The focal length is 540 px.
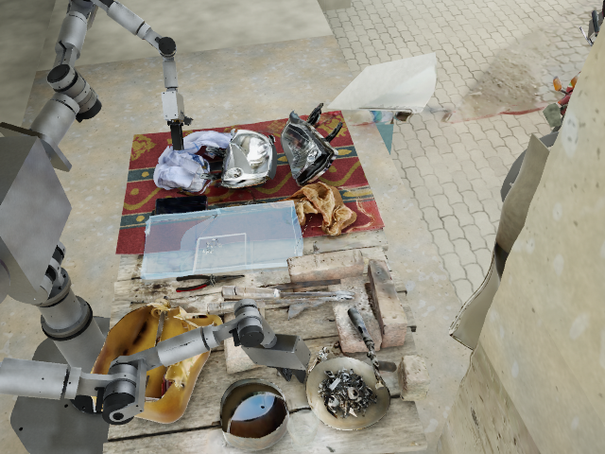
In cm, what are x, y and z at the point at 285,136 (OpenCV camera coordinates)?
(-5.9, -32.1, 192.9)

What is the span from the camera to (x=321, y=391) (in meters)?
1.349

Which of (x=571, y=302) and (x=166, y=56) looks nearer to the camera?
(x=571, y=302)

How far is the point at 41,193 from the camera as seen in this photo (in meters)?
1.318

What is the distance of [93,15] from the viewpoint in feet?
5.411

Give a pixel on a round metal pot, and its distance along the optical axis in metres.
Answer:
(260, 404), 1.302 metres

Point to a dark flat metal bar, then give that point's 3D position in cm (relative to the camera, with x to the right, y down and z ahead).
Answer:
(310,284), at (2.2, 15.9, 151.0)

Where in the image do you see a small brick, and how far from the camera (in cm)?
[415, 374], 126.6 cm

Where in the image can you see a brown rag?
(337, 217)

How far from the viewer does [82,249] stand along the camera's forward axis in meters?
2.759

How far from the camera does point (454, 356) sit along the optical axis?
2.285 m

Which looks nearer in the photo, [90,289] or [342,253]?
[342,253]

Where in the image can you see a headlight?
[256, 148]

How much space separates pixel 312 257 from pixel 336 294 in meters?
0.126

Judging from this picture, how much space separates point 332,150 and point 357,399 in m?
0.791

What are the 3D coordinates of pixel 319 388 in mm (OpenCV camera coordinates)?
(41, 403, 1357)

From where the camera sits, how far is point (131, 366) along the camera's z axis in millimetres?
1114

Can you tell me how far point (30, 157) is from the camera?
1.272 metres

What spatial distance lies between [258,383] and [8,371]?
56.3cm

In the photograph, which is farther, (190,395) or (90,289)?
(90,289)

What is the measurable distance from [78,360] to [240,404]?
0.662 m

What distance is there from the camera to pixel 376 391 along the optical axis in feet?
4.409
